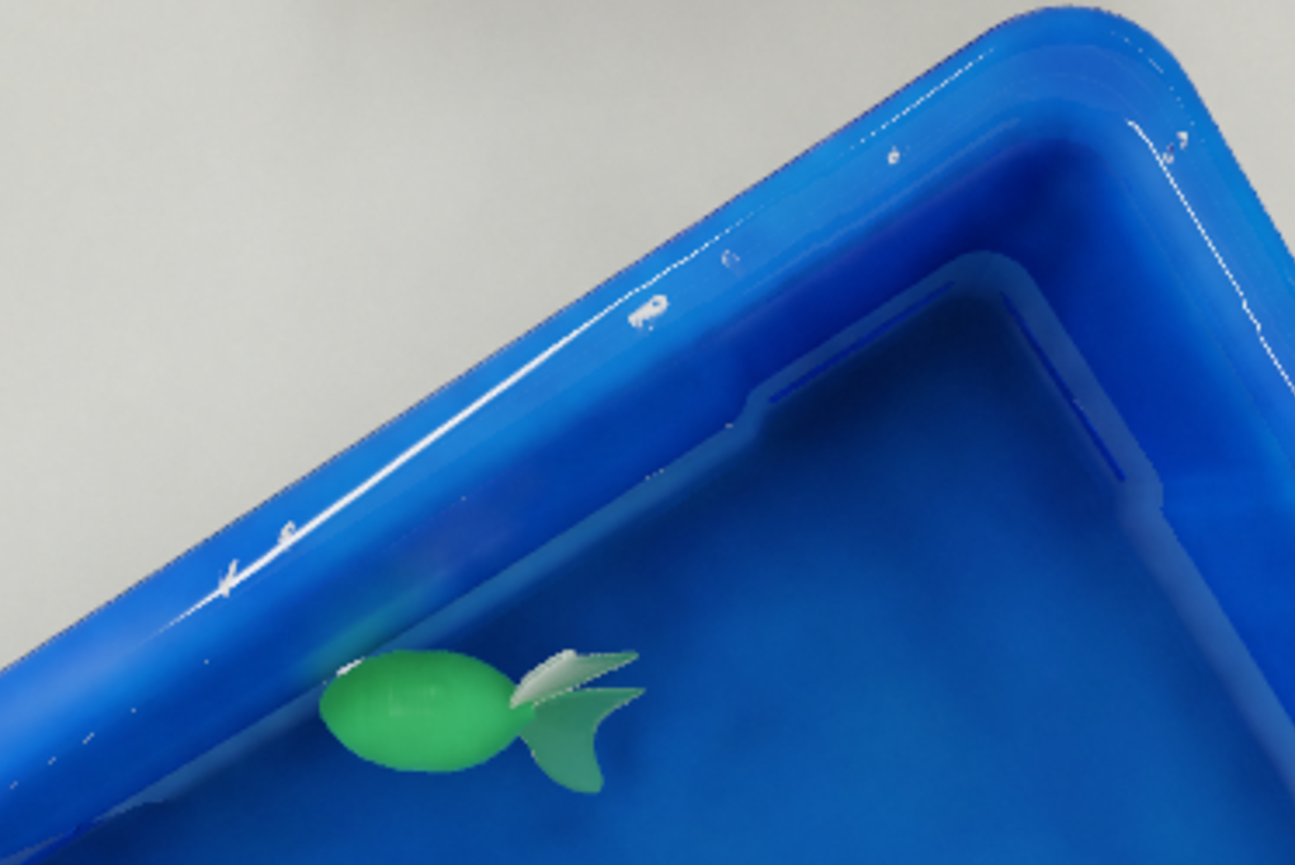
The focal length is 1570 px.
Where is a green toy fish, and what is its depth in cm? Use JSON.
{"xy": [394, 717], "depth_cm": 19.0}
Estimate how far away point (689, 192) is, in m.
0.223
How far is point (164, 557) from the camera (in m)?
0.227
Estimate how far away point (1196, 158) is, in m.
0.138
